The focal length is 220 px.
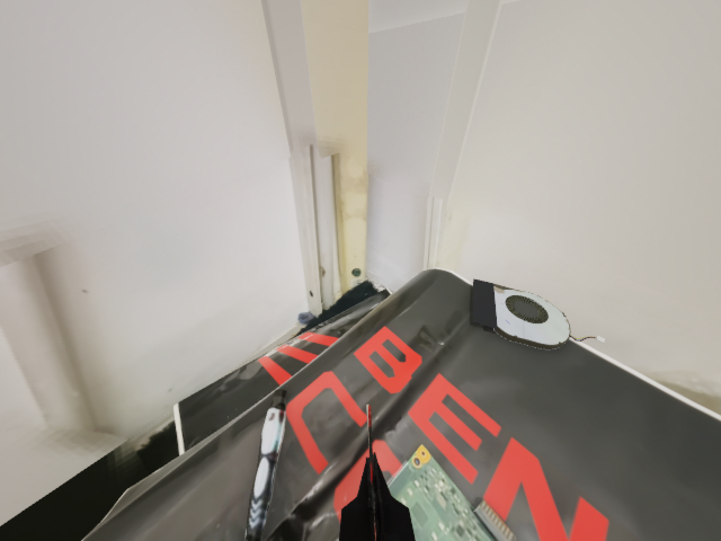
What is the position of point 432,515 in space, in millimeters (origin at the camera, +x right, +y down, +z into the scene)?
(46, 156, 137)

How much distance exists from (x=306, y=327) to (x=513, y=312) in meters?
0.356

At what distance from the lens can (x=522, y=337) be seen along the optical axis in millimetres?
230

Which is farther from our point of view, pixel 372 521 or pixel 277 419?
pixel 277 419

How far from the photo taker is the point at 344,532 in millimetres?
78

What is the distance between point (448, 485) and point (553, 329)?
0.195m

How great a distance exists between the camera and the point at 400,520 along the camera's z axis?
0.082m

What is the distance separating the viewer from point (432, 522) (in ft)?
0.444

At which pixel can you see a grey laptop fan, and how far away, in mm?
(531, 313), 256 mm

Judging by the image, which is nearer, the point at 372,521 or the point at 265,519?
the point at 372,521

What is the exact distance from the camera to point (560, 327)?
0.787 feet

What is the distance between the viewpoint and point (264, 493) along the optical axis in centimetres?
13.8

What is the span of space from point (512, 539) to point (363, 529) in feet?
0.395

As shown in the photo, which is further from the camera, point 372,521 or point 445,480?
point 445,480

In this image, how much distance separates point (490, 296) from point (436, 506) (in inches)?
8.48

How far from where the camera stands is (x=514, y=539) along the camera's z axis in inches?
5.04

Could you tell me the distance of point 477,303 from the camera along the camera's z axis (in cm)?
26.7

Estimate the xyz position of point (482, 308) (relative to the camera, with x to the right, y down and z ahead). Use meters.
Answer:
(0.148, 0.046, 0.262)
